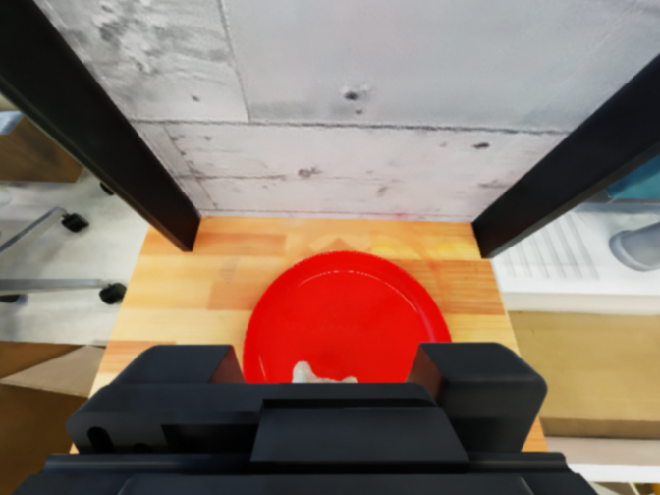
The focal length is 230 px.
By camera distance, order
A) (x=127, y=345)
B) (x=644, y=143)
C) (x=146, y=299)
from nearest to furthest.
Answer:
(x=644, y=143) < (x=127, y=345) < (x=146, y=299)

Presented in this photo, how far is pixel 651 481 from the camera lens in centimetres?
19.2

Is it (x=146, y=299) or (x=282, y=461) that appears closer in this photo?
(x=282, y=461)

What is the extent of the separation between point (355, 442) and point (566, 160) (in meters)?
0.248

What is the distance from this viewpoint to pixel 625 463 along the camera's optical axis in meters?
0.200

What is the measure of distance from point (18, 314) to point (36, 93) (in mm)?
1182

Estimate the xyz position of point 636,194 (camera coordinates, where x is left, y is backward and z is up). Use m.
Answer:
(-0.295, -0.244, 0.047)

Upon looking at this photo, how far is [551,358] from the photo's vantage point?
309 mm

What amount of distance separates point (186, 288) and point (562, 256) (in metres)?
0.416

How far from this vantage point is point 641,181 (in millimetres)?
226

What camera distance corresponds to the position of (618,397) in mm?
288

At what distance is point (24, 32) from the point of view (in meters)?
0.109

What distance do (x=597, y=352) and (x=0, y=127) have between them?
1.724 m

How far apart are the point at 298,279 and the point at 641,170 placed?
1.079 feet

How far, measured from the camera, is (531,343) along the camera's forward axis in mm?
321

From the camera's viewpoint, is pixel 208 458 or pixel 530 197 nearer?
pixel 208 458

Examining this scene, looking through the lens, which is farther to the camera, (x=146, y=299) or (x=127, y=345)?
(x=146, y=299)

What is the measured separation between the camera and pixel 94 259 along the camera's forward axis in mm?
833

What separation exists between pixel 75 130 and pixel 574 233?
468mm

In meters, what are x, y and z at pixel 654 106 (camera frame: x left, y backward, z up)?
(-0.177, -0.142, 0.075)

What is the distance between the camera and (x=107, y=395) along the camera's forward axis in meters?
0.034

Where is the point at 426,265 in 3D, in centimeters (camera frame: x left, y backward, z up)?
(-10.4, -25.8, -2.4)

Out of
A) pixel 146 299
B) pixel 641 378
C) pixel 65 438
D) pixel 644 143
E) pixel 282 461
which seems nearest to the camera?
pixel 282 461
